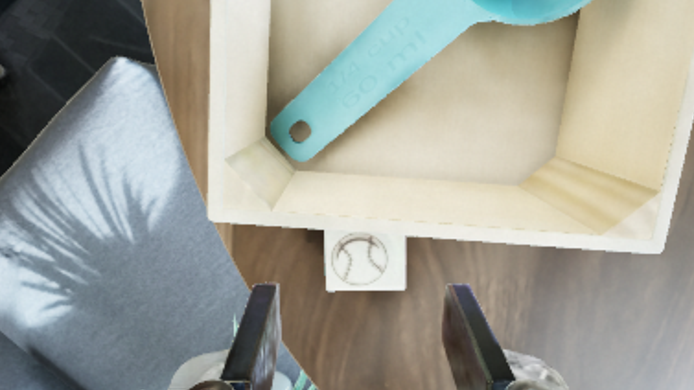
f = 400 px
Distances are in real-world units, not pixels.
[request] Estimate the distance that separates point (251, 46) and point (120, 348).
[reply] 995 millimeters.
[request] Quick one: depth of point (415, 343)?
[reply] 195 millimeters.
[request] So which is further, point (120, 348) or point (564, 190)?
[reply] Point (120, 348).
[request] distance camera point (451, 32)
[reply] 128 millimeters.
[request] Depth to point (251, 46), please.
[reply] 128 millimeters.
[request] So how far away from us is point (157, 127) in this picture?
[reply] 819 millimeters.
[request] I'd like to know the distance between point (157, 127) and point (260, 111).
[reply] 766 millimeters.
